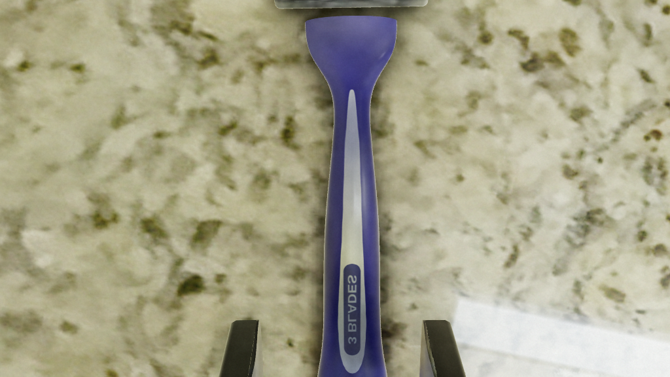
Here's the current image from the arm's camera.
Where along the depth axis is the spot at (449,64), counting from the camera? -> 19.6 cm
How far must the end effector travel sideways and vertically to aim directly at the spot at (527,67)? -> 4.9 cm to the right / 6.5 cm up
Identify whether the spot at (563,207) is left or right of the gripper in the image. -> right
